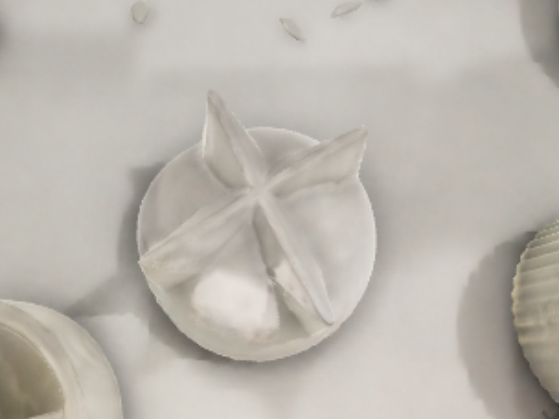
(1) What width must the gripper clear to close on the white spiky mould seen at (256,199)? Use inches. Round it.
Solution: 3 in
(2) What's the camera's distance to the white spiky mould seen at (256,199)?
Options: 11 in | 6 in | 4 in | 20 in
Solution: 6 in
